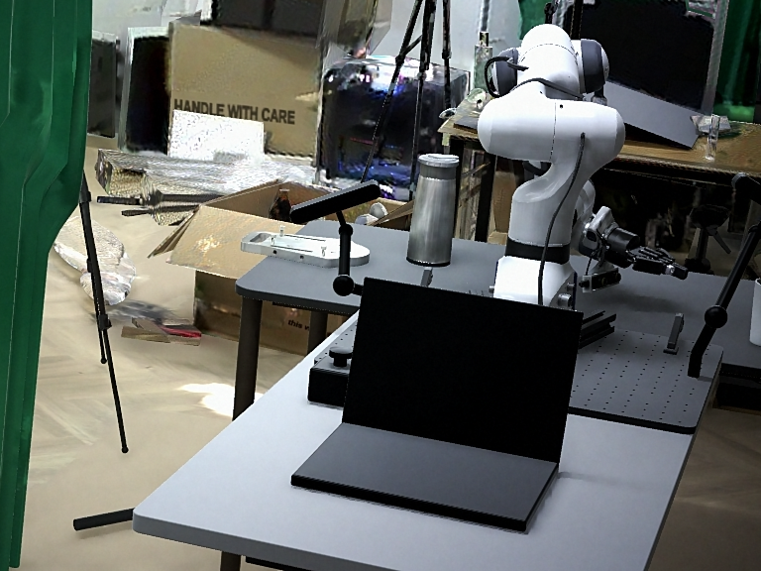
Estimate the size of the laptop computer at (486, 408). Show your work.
Real span ≈ 33.9 cm
Opposite edges: (347, 380), (565, 424)
Apparent span = √((565 − 347)² + (424 − 380)²) = 222 px
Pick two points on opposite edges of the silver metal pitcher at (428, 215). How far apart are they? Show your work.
Real span ≈ 9.0 cm
Opposite edges: (412, 214), (453, 217)
Apparent span = √((453 − 412)² + (217 − 214)²) = 41 px
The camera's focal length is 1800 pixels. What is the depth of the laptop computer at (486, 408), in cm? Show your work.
Distance from the camera = focal length × real span / apparent span = 1800 × 33.9 / 222 = 274.9 cm
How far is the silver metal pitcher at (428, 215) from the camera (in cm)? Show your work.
Distance from the camera = focal length × real span / apparent span = 1800 × 9.0 / 41 = 395.1 cm
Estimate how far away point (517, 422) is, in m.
2.698
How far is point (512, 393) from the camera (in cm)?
270.1
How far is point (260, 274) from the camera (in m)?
3.790
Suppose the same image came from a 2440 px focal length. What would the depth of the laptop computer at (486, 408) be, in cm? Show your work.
Distance from the camera = focal length × real span / apparent span = 2440 × 33.9 / 222 = 372.6 cm
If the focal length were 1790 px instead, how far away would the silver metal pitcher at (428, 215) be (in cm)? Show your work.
Distance from the camera = focal length × real span / apparent span = 1790 × 9.0 / 41 = 392.9 cm
